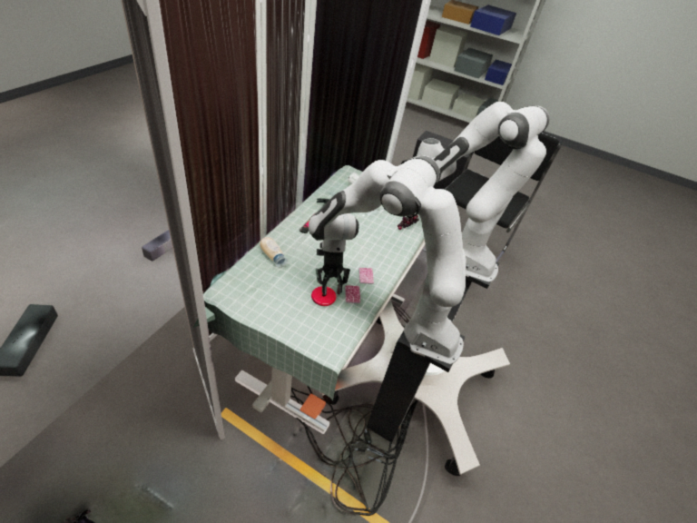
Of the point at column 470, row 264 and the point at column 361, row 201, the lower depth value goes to the point at column 361, row 201.
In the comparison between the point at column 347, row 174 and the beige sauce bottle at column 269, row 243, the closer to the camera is the beige sauce bottle at column 269, row 243.
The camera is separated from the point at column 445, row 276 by 4.2 feet.
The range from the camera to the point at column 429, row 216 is 3.9 feet.
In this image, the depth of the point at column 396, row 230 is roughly 6.8 feet.
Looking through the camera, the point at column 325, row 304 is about 5.4 feet away.
